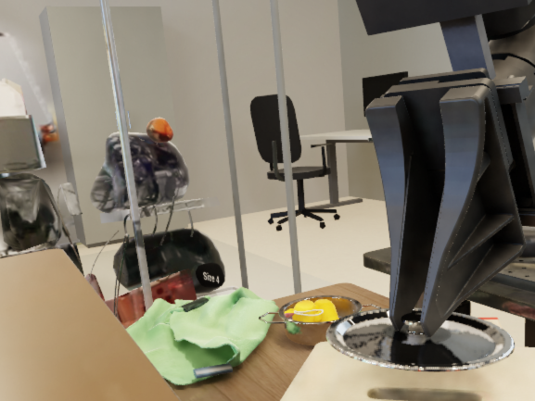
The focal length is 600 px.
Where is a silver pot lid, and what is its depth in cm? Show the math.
Location: (462, 340)
Opposite edges: (326, 335), (514, 344)
Apparent span = √((514 - 326)² + (344 - 335)²) = 188 px
Actual span ≈ 9.6 cm
Distance from the camera = focal length × actual span / apparent span = 600 × 9.6 / 188 = 30.6 cm
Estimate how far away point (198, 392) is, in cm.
59.6
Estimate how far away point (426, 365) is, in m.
0.28
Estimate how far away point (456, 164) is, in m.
0.30
